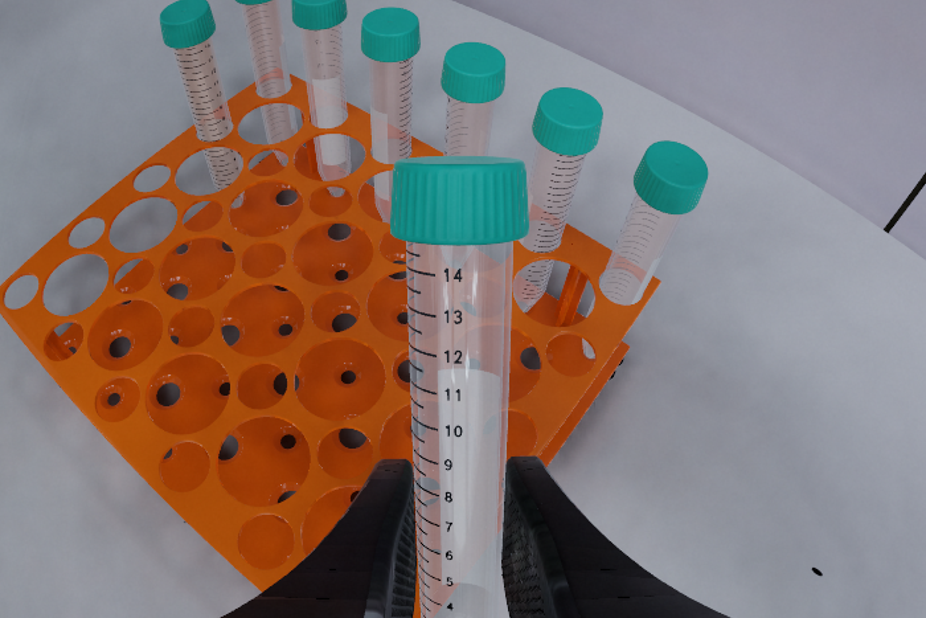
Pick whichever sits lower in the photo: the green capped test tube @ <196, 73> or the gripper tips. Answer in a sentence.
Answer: In the photo, the gripper tips appear lower than the green capped test tube @ <196, 73>.
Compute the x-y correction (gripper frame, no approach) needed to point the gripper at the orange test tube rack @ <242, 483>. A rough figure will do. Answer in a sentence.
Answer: The gripper should go 8 cm to the left and 6 cm down.
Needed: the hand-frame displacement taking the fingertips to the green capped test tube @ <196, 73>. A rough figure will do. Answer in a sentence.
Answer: The move that takes the tool tip to the green capped test tube @ <196, 73>, in its own frame, is 10 cm to the left, 9 cm up and 15 cm forward.
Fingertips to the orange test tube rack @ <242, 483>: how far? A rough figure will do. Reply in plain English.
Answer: Straight-line range from the fingertips to the orange test tube rack @ <242, 483>: 14 cm.
